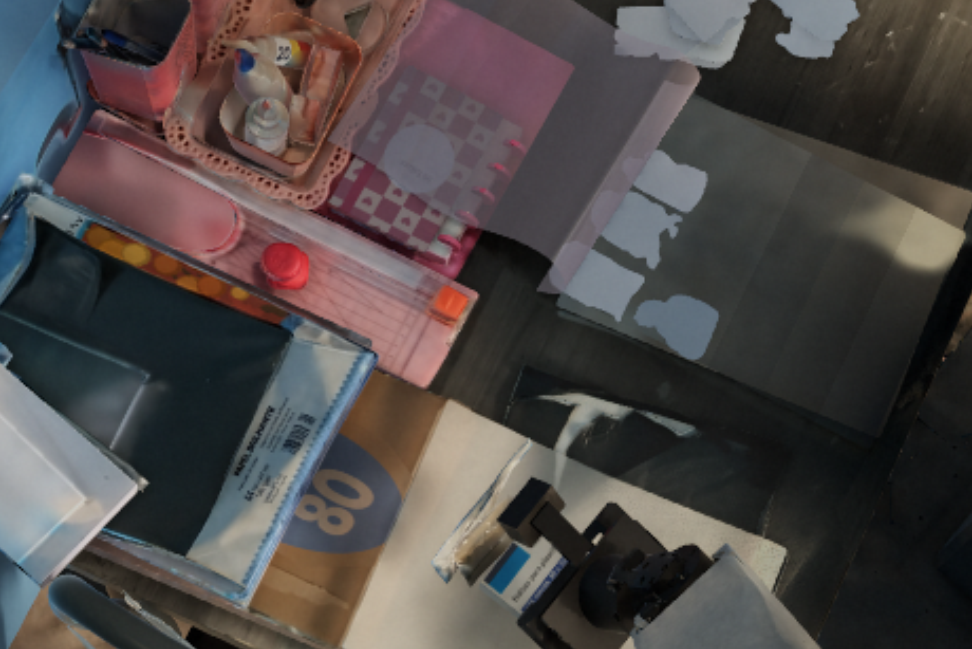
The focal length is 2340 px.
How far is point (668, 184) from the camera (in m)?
1.97
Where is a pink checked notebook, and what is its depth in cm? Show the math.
Pixel: (387, 214)
Opposite edges: (340, 180), (458, 251)
Apparent size = √((458 − 340)² + (251 − 180)²) = 138 px
True size ≈ 11.5 cm
Distance from the camera = focal length × true size ÷ apparent size = 2340 × 11.5 ÷ 138 = 195.0 cm
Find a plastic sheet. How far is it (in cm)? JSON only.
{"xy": [890, 176], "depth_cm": 198.4}
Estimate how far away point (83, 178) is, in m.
1.94
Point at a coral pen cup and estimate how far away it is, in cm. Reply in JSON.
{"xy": [117, 9], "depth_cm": 191.4}
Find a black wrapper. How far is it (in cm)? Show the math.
Pixel: (717, 468)
Opposite edges: (509, 402), (775, 490)
Apparent size = √((775 − 509)² + (490 − 402)²) = 280 px
True size ≈ 23.1 cm
Distance from the camera = focal length × true size ÷ apparent size = 2340 × 23.1 ÷ 280 = 193.1 cm
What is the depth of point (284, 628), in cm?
186.4
